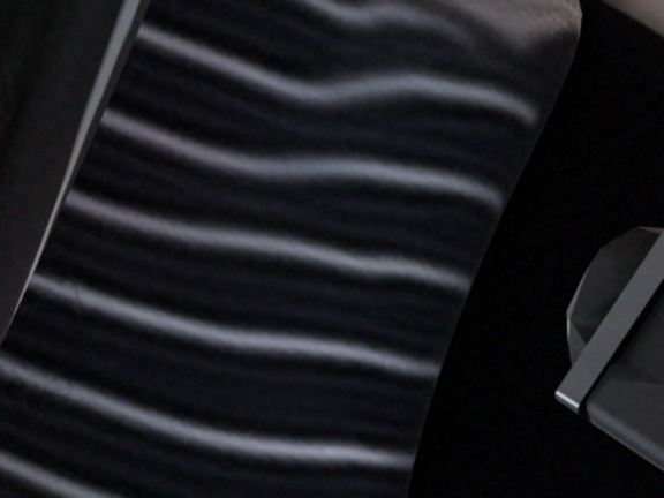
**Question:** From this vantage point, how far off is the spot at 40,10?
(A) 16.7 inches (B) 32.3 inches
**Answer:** A

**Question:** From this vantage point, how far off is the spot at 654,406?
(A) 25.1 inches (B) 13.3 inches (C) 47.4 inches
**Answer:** B

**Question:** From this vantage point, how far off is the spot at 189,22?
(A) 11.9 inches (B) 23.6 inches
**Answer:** B

